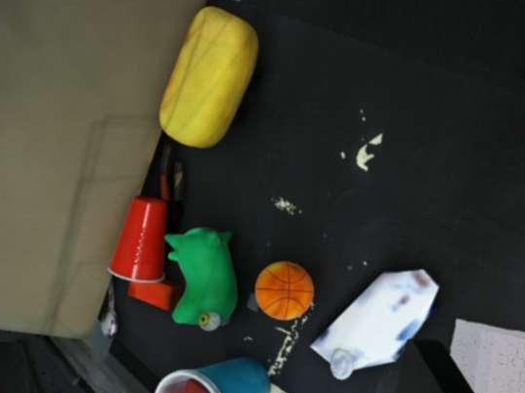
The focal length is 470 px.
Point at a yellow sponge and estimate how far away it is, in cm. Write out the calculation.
Location: (211, 71)
Opposite edges: (185, 144), (234, 15)
Apparent span = √((234 − 185)² + (144 − 15)²) = 138 px
Actual span ≈ 14.4 cm
Depth = focal length × actual span ÷ apparent span = 470 × 14.4 ÷ 138 = 49.0 cm
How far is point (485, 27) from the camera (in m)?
1.061
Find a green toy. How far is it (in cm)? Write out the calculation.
Location: (196, 249)
Opposite edges: (198, 227), (206, 330)
Apparent span = √((206 − 198)² + (330 − 227)²) = 103 px
Actual span ≈ 11.9 cm
Depth = focal length × actual span ÷ apparent span = 470 × 11.9 ÷ 103 = 54.3 cm
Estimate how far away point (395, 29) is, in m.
1.171
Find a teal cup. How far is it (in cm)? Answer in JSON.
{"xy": [242, 387], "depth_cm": 49.8}
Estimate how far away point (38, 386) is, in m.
0.685
